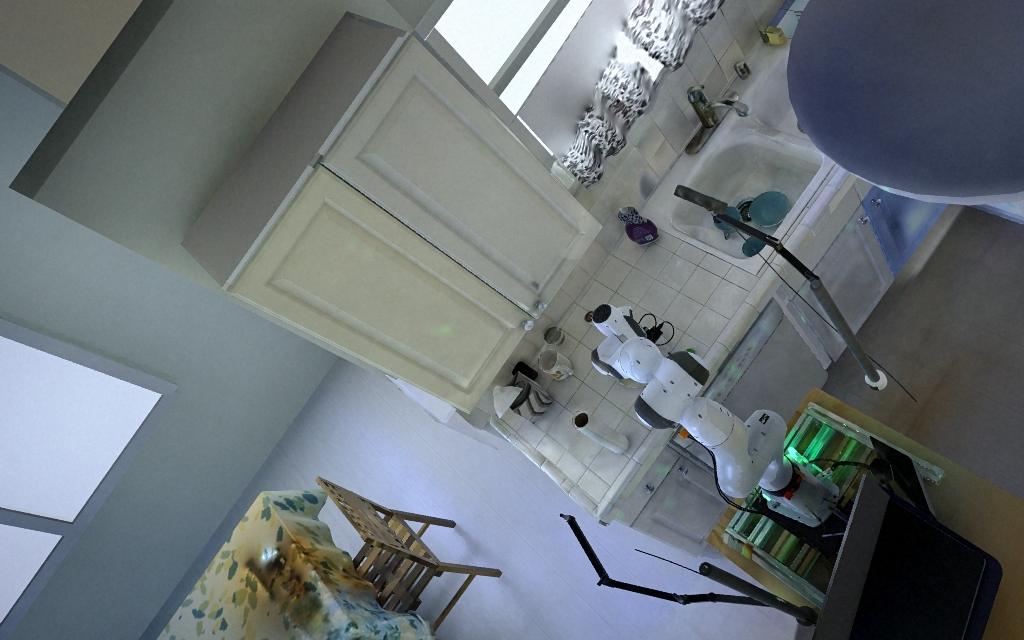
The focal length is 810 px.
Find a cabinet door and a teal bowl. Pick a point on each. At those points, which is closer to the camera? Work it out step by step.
Cabinet door: at (369, 278), depth ~ 199.4 cm
Teal bowl: at (769, 204), depth ~ 293.9 cm
Depths: 199.4 < 293.9
Closer: cabinet door
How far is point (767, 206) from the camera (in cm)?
294.2
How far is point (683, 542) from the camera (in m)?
3.073
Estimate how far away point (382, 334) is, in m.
2.099
